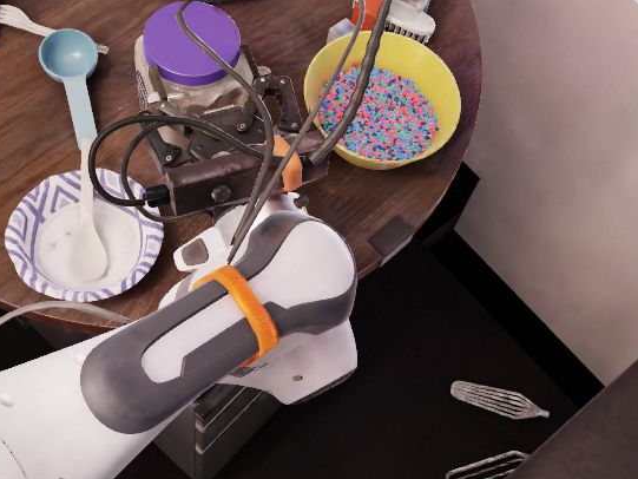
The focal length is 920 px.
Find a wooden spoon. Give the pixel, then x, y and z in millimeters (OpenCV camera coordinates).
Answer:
(83,255), at (-239, 16, 947)

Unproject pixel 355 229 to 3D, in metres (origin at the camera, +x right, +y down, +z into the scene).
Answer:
(0.040, -0.011, 1.005)

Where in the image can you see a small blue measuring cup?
[63,52]

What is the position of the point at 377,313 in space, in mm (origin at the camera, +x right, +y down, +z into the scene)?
(136, 170, 2113)

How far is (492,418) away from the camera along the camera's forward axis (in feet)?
6.673

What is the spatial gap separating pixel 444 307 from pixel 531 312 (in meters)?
0.283

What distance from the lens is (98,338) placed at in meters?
0.587

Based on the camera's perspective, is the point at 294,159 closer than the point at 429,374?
Yes

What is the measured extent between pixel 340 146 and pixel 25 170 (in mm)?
334

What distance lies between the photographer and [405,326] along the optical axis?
6.912 feet

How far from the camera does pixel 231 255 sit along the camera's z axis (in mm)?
664

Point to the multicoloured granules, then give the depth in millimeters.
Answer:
(373, 117), 1041 millimeters

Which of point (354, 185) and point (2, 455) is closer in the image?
point (2, 455)

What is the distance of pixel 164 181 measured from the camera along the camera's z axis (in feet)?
3.293

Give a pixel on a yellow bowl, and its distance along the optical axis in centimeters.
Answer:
(435, 72), 104.6 centimeters

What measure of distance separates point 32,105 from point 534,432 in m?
1.405

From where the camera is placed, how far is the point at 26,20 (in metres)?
1.064

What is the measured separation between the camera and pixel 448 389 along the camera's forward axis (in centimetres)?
205.2

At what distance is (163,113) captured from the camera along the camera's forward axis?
87.1 centimetres

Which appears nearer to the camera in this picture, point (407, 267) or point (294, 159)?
point (294, 159)

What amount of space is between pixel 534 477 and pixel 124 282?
968 millimetres
